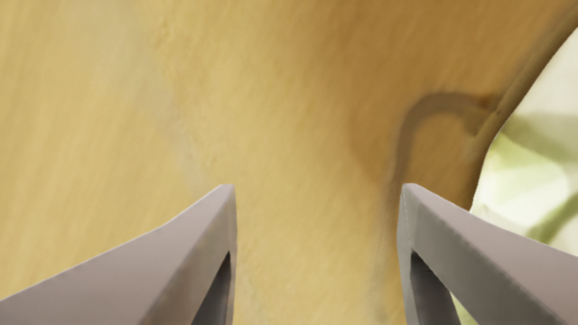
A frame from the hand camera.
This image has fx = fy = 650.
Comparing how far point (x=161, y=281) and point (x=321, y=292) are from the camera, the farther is point (x=321, y=292).
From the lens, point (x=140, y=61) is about eighteen centimetres away.
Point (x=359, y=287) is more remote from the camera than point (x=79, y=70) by four centimetres.
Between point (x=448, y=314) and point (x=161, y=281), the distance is six centimetres.
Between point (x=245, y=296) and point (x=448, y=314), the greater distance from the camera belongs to point (x=245, y=296).
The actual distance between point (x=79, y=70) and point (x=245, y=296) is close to nine centimetres.
